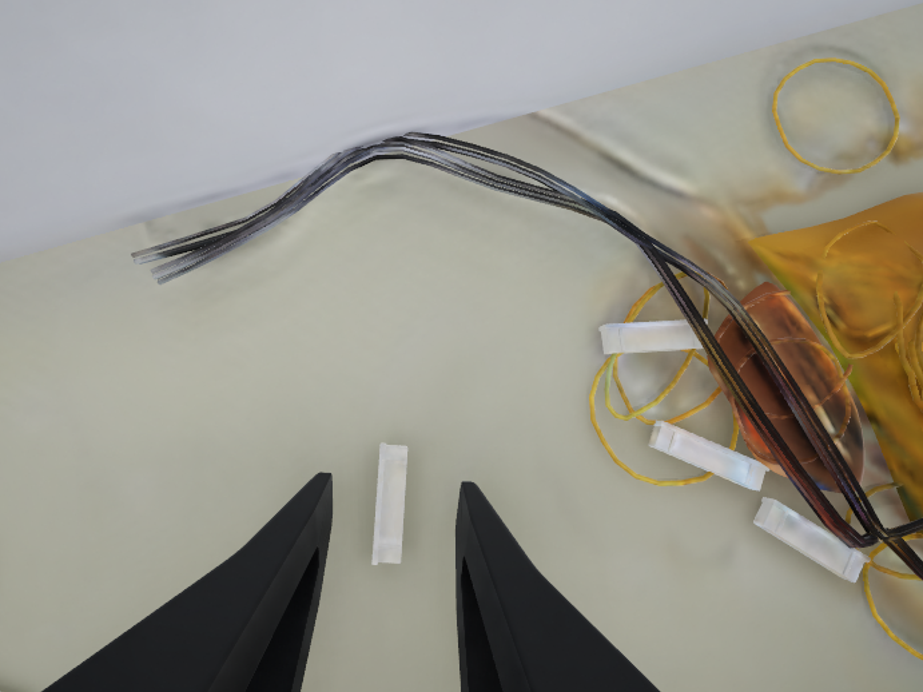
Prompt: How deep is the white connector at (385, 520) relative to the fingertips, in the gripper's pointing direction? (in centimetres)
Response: ~1.4 centimetres

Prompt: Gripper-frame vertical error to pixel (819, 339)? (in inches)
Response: 0.6 inches up

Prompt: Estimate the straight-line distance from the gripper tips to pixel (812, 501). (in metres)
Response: ~0.110 metres

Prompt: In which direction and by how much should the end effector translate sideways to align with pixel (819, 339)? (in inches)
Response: 4.9 inches to the right

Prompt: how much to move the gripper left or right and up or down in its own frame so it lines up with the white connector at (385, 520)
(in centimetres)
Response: 0.4 centimetres to the left and 2.2 centimetres down

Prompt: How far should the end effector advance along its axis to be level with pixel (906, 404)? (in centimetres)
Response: ~3.3 centimetres

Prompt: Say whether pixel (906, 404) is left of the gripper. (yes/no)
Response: No

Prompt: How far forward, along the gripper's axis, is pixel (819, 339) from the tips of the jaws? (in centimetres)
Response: ~5.1 centimetres

